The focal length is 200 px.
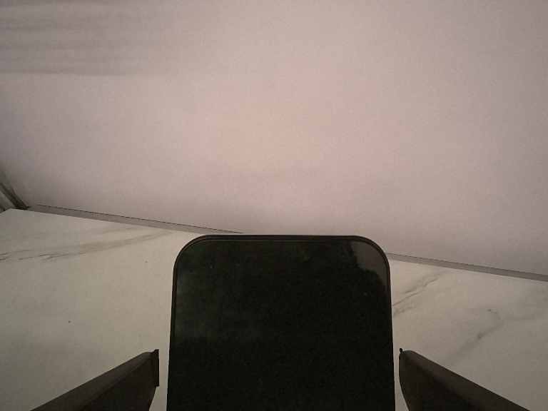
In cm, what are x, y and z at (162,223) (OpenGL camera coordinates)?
(-18.8, -3.1, -33.3)

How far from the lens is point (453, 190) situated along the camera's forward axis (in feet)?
0.704

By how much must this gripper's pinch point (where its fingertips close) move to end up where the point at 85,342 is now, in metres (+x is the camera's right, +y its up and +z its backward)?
(-0.176, -0.067, -0.112)

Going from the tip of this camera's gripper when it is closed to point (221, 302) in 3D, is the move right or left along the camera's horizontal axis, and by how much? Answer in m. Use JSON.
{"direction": "left", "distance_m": 0.018}

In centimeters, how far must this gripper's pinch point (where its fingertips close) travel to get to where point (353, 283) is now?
4.3

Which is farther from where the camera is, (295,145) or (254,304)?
(295,145)

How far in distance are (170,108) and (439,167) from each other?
0.959 ft

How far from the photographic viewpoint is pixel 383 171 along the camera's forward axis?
0.217 metres

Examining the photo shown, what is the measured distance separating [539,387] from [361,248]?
0.829ft

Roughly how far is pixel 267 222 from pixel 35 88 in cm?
32.4

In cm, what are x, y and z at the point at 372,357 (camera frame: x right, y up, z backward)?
(3.1, -4.8, -6.3)

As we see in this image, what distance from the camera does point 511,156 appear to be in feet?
0.610

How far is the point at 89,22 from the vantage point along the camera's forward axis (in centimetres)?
18.6

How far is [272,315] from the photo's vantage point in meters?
0.063

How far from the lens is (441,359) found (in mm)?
177

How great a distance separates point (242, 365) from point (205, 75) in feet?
0.747

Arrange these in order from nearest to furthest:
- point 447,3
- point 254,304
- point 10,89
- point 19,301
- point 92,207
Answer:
point 254,304, point 447,3, point 19,301, point 10,89, point 92,207

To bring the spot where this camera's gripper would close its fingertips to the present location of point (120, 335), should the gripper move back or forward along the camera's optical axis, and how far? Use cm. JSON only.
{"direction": "forward", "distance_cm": 11.6}

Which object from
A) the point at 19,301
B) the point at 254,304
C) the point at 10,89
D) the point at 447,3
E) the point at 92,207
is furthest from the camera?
the point at 92,207

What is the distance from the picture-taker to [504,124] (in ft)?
0.566

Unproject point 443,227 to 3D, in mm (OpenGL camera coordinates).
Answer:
(210, -28, -246)

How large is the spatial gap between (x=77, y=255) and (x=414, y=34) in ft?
1.417

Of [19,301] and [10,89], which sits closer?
[19,301]

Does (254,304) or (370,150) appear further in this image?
(370,150)

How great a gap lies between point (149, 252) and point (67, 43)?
0.240 m

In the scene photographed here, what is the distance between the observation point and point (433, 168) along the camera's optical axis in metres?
0.205

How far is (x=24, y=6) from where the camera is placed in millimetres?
188
